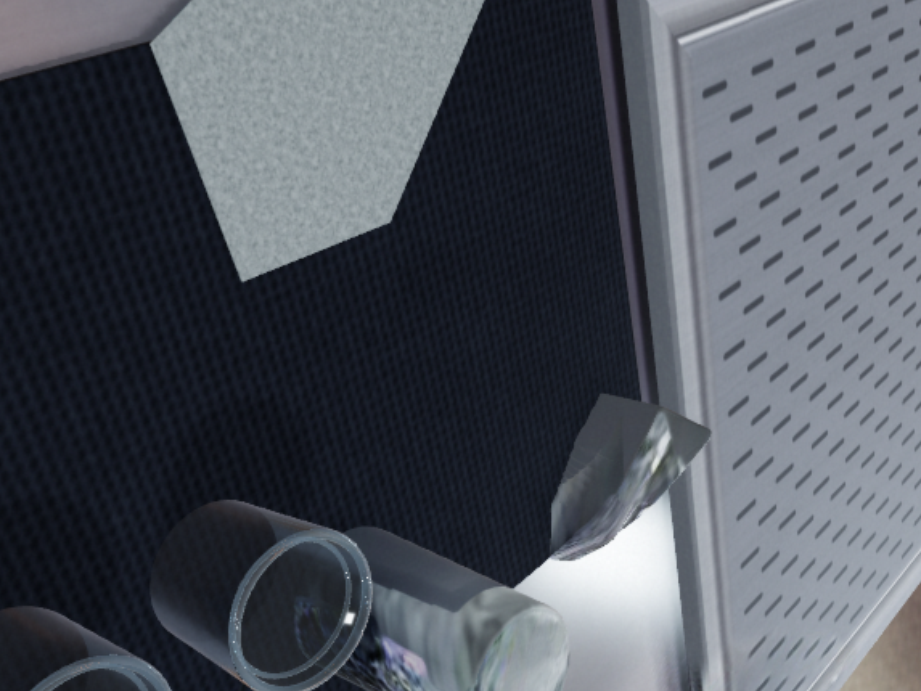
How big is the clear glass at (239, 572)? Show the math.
True size ≈ 11.2 cm
Endpoints: (173, 528), (353, 649)
Apparent size = √((353 − 173)² + (649 − 528)²) = 217 px
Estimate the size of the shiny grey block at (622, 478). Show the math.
True size ≈ 12.3 cm
Endpoints: (584, 555), (659, 405)
Apparent size = √((659 − 584)² + (555 − 405)²) = 168 px
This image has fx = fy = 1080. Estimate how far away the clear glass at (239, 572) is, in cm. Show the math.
Depth = focal length × true size ÷ apparent size = 1080 × 11.2 ÷ 217 = 55.7 cm
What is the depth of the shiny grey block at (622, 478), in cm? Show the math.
Depth = focal length × true size ÷ apparent size = 1080 × 12.3 ÷ 168 = 79.1 cm
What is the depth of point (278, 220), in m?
0.572
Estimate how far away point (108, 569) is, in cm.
53.9
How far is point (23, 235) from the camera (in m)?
0.474
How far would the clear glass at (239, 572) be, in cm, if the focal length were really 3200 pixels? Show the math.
Depth = focal length × true size ÷ apparent size = 3200 × 11.2 ÷ 217 = 165.2 cm
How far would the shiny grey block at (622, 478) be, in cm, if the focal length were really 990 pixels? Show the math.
Depth = focal length × true size ÷ apparent size = 990 × 12.3 ÷ 168 = 72.5 cm
